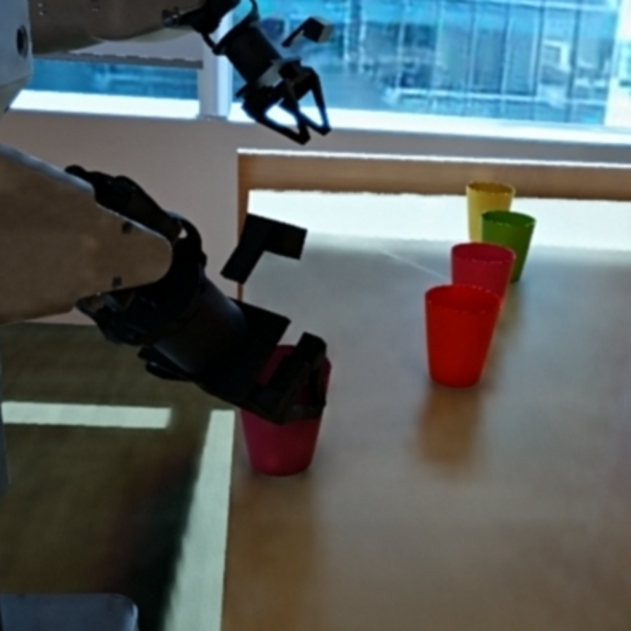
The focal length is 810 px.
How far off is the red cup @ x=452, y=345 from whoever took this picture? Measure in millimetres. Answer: It's about 780 mm away.
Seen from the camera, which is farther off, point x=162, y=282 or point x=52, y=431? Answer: Point x=52, y=431 is further away.
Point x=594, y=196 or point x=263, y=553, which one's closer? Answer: Point x=263, y=553, I think.
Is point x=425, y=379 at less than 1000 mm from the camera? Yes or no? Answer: yes
